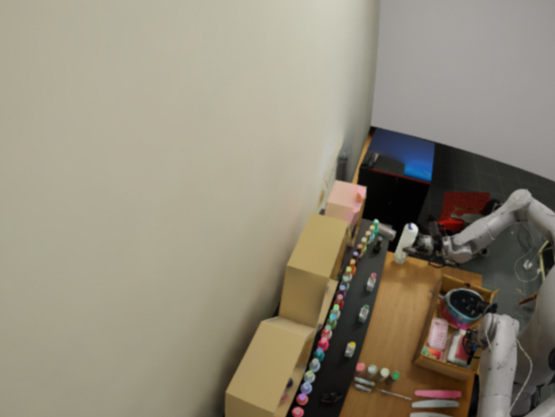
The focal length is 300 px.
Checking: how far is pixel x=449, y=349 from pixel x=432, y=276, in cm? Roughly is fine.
35 centimetres
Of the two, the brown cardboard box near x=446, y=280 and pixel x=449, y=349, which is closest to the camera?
pixel x=449, y=349
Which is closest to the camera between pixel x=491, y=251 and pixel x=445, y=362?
pixel x=445, y=362
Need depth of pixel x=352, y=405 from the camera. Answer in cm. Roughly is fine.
81 centimetres
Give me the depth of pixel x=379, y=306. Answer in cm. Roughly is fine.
105 centimetres
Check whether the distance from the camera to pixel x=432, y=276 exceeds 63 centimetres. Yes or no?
yes
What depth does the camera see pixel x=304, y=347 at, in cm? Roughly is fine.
73 centimetres
